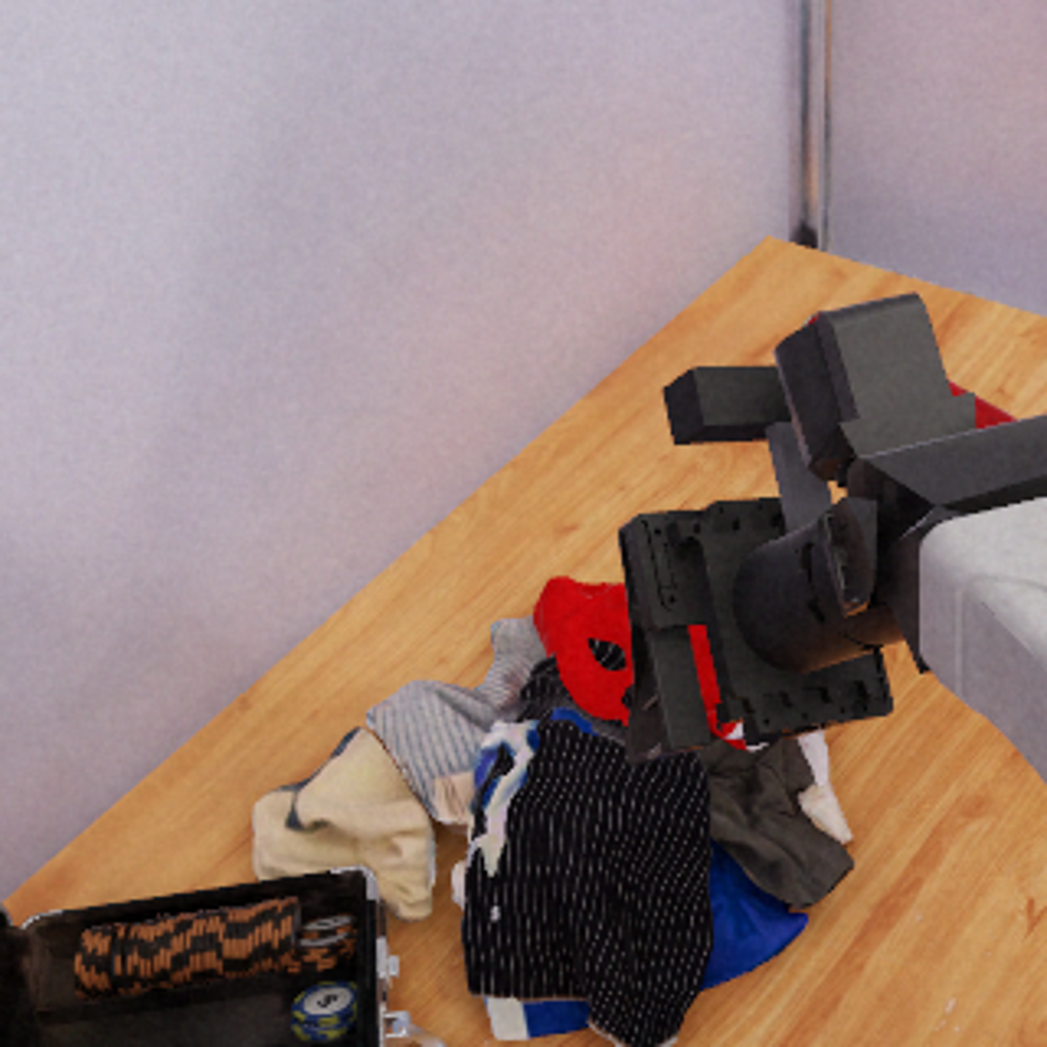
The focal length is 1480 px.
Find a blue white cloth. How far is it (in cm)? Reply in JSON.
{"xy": [741, 940], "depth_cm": 80.0}
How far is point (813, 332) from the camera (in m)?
0.548
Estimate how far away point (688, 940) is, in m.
0.796
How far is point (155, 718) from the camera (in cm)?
95.4
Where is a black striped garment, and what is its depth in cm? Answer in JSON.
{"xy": [610, 930], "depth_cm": 77.3}
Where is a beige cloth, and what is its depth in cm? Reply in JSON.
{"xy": [374, 822], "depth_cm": 85.9}
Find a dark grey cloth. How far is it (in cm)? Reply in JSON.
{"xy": [793, 871], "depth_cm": 79.4}
